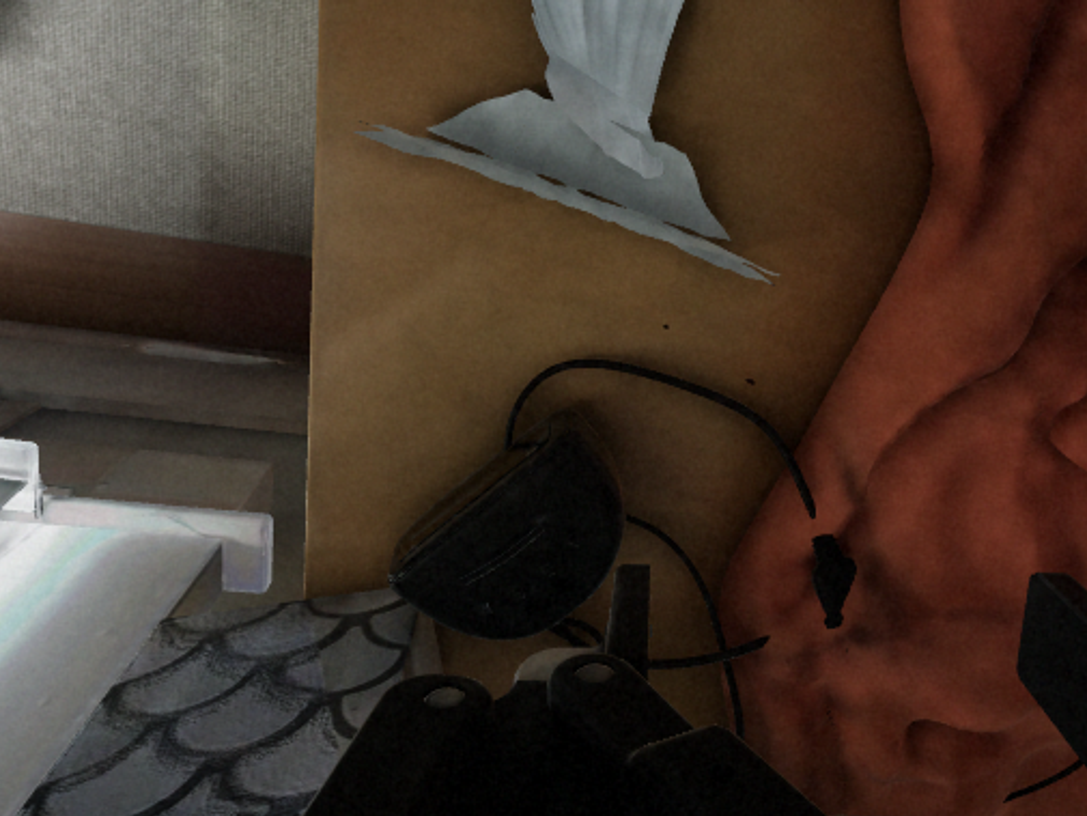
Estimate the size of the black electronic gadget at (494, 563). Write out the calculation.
Actual size ≈ 9.5 cm
Edges: (428, 616), (615, 467)
Size in pixels = sqrt((615 - 428)^2 + (616 - 467)^2) = 239 px
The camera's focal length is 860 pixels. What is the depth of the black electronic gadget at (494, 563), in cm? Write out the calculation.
Distance from the camera = focal length * actual size / size in pixels = 860 * 9.5 / 239 = 34.2 cm
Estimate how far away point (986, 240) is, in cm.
32.2
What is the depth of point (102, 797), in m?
0.28
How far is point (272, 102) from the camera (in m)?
0.98
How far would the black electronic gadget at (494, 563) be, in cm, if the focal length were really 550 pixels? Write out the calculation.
Distance from the camera = focal length * actual size / size in pixels = 550 * 9.5 / 239 = 21.9 cm
